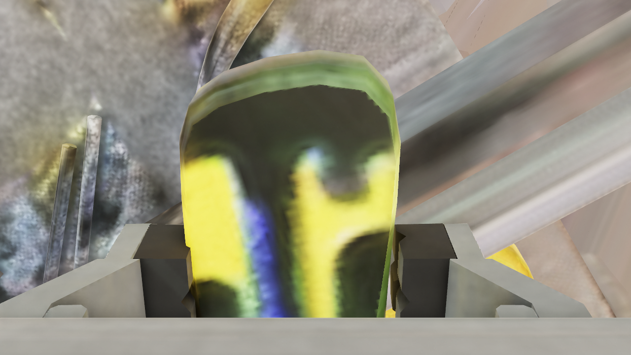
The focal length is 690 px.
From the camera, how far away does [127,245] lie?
126 mm

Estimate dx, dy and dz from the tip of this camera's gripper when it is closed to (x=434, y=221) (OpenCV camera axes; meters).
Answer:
(0.033, -0.005, 0.030)

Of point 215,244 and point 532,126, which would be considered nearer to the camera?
point 215,244

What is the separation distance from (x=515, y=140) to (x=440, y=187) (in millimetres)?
25

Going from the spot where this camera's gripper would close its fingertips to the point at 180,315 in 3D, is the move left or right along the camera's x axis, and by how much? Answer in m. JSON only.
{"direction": "left", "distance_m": 0.021}

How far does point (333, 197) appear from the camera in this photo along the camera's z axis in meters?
0.122

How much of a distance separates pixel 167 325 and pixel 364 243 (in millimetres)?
47

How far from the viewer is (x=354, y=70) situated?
0.115 meters

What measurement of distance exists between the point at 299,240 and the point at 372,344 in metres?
0.045

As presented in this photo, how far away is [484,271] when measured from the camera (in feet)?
0.381

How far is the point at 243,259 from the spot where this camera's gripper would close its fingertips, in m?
0.019

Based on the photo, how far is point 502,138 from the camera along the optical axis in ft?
0.658

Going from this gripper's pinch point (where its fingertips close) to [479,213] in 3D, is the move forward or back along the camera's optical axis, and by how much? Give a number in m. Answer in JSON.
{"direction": "forward", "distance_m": 0.026}

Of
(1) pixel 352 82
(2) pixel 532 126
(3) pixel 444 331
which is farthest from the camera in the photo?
(2) pixel 532 126

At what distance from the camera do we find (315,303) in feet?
0.425

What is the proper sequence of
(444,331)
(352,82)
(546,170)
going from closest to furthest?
1. (444,331)
2. (352,82)
3. (546,170)

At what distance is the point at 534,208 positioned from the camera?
16.7cm

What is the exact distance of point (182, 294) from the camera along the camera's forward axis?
0.408 ft

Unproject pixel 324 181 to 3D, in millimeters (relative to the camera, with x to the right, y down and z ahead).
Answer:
(2, 1, 120)

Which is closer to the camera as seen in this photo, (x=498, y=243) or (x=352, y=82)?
(x=352, y=82)

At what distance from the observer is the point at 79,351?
3.17 inches

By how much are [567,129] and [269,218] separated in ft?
0.279

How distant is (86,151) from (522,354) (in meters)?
0.235

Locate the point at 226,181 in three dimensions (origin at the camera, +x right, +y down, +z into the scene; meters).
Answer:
(-0.015, 0.001, 0.121)

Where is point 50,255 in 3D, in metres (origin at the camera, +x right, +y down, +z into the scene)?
(-0.115, 0.034, 0.300)

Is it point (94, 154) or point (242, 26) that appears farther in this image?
point (94, 154)

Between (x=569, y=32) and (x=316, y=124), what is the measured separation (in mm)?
117
